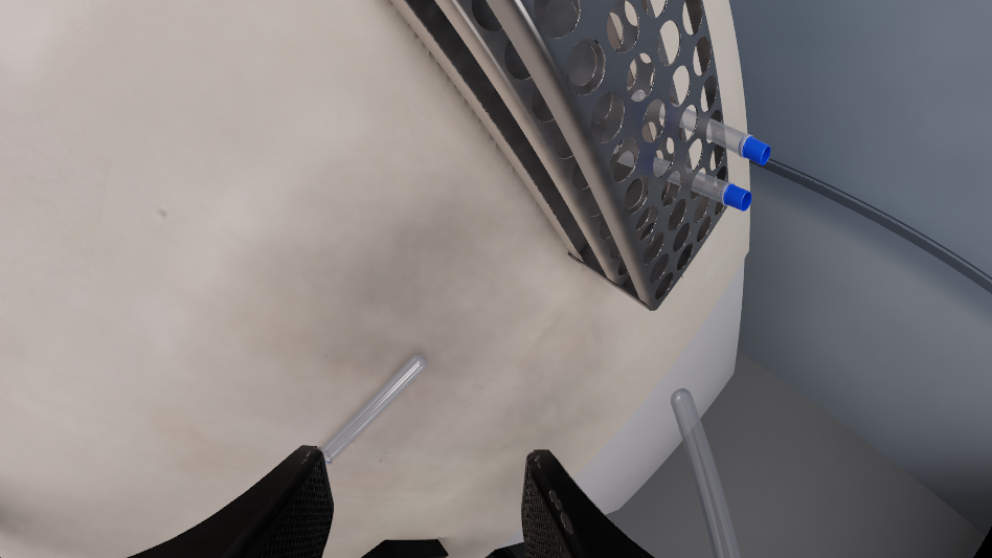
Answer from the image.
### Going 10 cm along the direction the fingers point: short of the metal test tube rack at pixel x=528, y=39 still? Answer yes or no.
No.

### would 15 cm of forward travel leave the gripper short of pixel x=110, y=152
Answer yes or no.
No.

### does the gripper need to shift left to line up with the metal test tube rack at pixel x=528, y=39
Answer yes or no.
No.

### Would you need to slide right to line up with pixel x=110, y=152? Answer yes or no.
No.

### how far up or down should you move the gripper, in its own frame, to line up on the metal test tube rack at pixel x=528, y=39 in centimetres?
10.9 cm up.

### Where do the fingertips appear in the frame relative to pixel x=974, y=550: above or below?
Above.

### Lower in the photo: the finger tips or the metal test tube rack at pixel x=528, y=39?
The finger tips.

